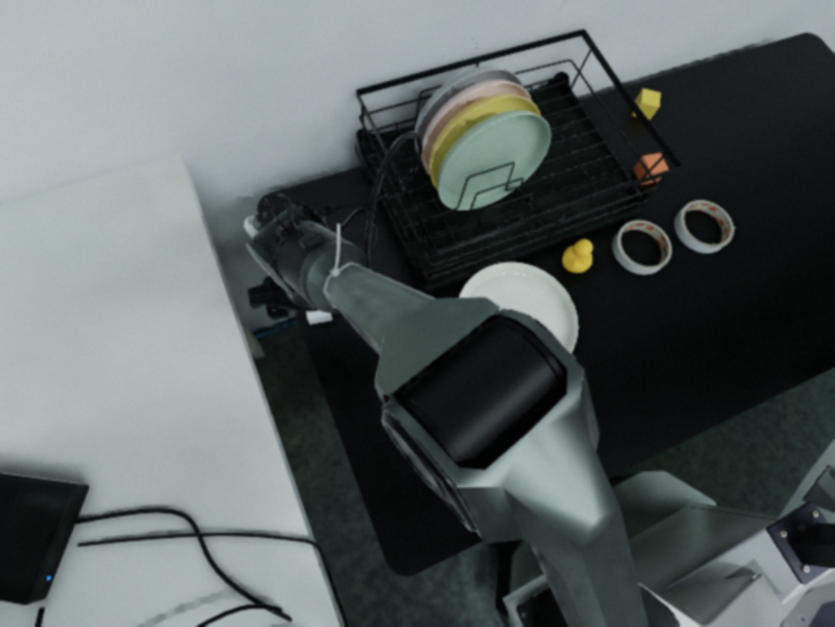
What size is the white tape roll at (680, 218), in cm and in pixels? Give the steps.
Actual size ~ 9.1 cm
Opposite edges: (683, 206), (723, 246)
Size in pixels = sqrt((723 - 683)**2 + (246 - 206)**2) = 57 px
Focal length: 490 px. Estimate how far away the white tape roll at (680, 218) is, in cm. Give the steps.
Depth = focal length * actual size / size in pixels = 490 * 9.1 / 57 = 78.2 cm
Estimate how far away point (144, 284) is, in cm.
63.0
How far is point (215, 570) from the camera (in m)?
0.52
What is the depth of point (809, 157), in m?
0.92
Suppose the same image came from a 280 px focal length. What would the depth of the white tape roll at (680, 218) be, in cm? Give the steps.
Depth = focal length * actual size / size in pixels = 280 * 9.1 / 57 = 44.7 cm
